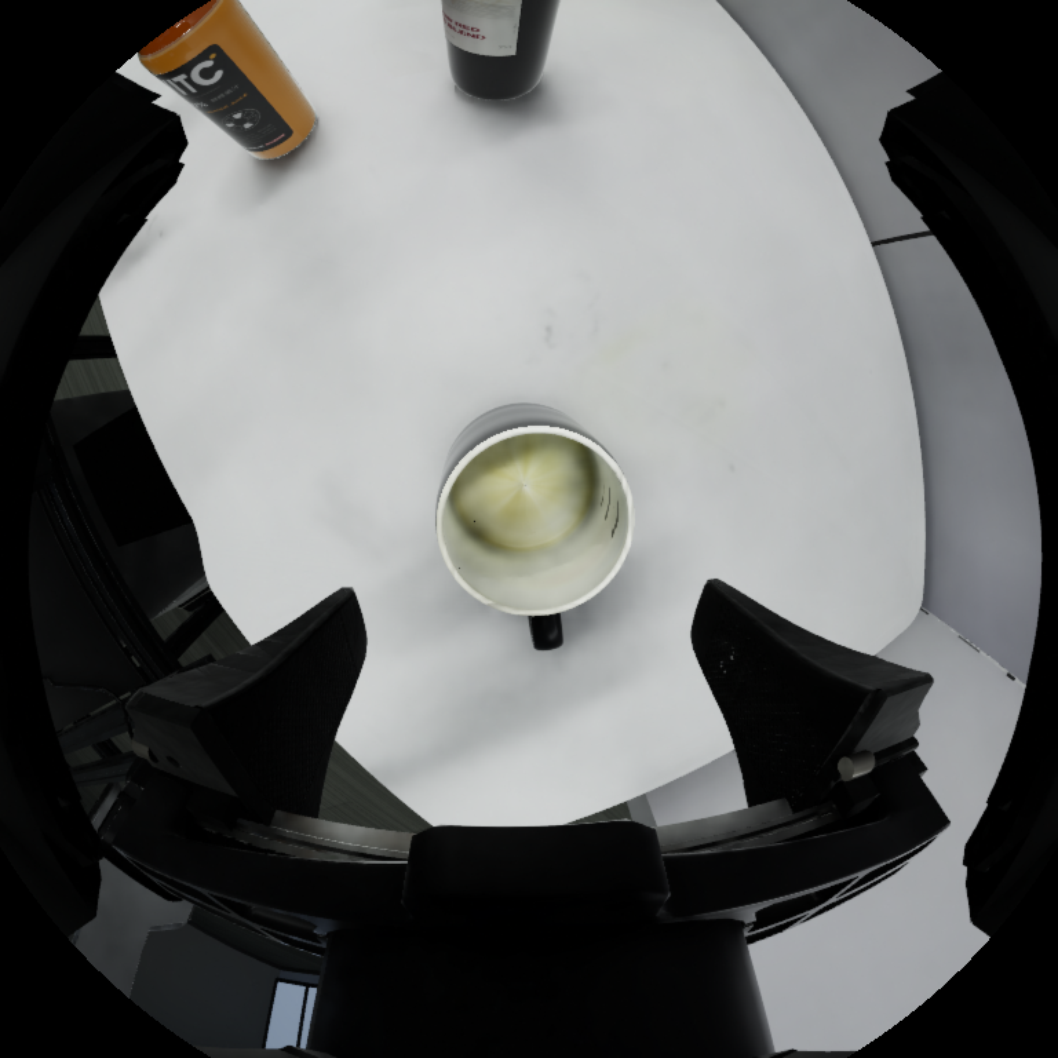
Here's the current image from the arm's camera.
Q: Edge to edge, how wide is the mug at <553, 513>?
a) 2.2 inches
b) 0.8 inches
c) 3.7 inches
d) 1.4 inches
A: c) 3.7 inches
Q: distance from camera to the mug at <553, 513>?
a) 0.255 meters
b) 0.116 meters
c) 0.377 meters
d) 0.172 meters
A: a) 0.255 meters
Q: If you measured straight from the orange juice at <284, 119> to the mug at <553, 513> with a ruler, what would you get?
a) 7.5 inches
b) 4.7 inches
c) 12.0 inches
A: c) 12.0 inches
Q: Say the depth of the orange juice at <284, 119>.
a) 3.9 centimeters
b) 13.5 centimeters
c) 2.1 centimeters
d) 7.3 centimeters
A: b) 13.5 centimeters
